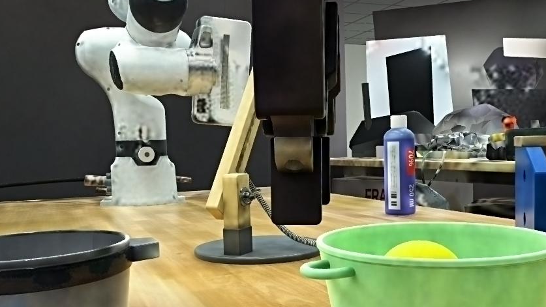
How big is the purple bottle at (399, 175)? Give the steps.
Real size ≈ 14.2 cm
Edges: (398, 128), (400, 215)
Size in pixels = √((400 − 398)² + (215 − 128)²) = 87 px
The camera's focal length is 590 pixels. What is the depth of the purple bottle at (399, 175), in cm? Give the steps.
Depth = focal length × real size ÷ size in pixels = 590 × 14.2 ÷ 87 = 96.3 cm
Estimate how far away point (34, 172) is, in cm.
206.6
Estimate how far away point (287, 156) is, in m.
0.24
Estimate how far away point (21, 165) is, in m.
2.05
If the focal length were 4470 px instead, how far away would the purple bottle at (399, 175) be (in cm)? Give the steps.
Depth = focal length × real size ÷ size in pixels = 4470 × 14.2 ÷ 87 = 729.6 cm
